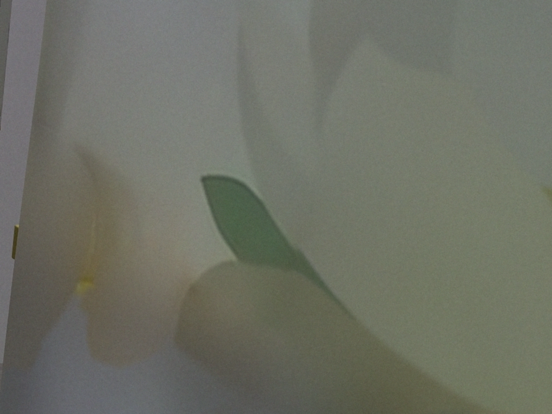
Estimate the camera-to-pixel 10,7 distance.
~107.8 centimetres
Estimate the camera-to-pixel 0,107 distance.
~109.2 centimetres
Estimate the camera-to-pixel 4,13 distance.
~107.5 centimetres
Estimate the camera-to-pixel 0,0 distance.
~107.0 centimetres
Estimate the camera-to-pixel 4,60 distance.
~108.4 centimetres
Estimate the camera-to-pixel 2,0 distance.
~107.1 centimetres
